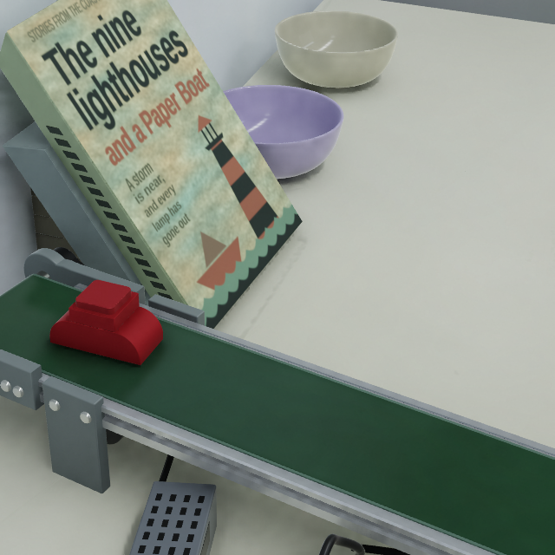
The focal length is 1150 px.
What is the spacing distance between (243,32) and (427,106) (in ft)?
0.740

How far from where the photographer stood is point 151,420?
636 mm

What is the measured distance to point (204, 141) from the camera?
0.867 meters

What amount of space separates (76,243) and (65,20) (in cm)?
15.3

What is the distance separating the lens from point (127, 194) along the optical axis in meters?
0.783

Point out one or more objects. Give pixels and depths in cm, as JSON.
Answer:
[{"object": "book", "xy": [182, 242], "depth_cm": 81.3}, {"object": "red block", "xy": [111, 329], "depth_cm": 66.9}, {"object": "grey slab", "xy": [101, 253], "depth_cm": 79.9}, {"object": "beige bowl", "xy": [327, 58], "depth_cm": 115.8}]

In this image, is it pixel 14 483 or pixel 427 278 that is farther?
pixel 427 278

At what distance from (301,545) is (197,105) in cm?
37.1

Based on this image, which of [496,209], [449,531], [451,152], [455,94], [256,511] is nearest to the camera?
[449,531]

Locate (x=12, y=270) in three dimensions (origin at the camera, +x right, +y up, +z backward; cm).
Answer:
(-19.7, 0.5, -85.1)

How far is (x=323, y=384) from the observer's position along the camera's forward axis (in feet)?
2.180

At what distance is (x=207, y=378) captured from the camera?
66.8 centimetres

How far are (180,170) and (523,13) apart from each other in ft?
2.890

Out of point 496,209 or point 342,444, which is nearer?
point 342,444

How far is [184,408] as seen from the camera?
643mm

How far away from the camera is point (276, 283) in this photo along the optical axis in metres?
0.877

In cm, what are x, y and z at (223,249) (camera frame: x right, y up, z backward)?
(-4.0, 2.1, -84.8)

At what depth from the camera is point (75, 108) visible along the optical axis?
766 millimetres
